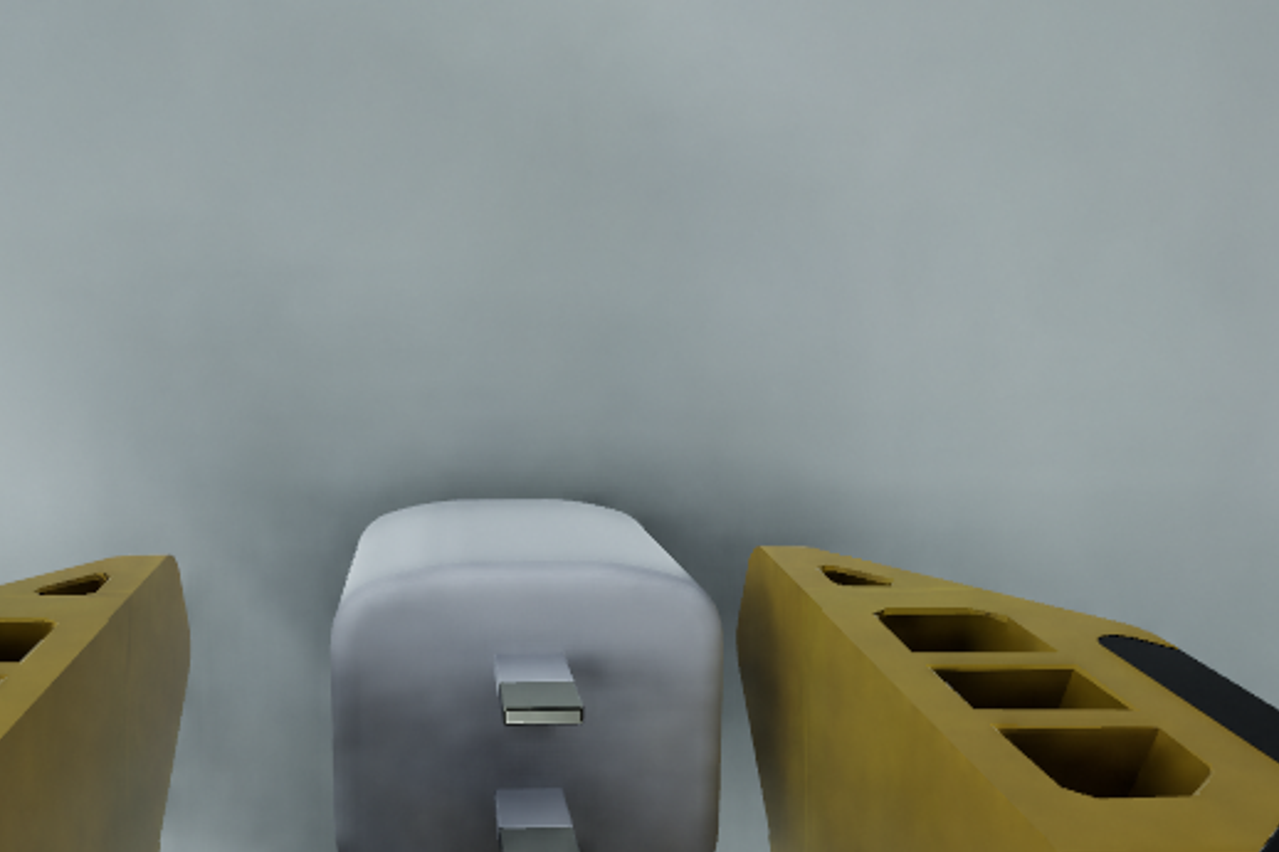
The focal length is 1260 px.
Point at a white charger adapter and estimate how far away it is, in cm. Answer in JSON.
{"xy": [462, 702], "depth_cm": 11.4}
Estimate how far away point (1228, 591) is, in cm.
15.8
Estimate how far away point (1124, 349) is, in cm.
15.3
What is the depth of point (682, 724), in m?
0.114
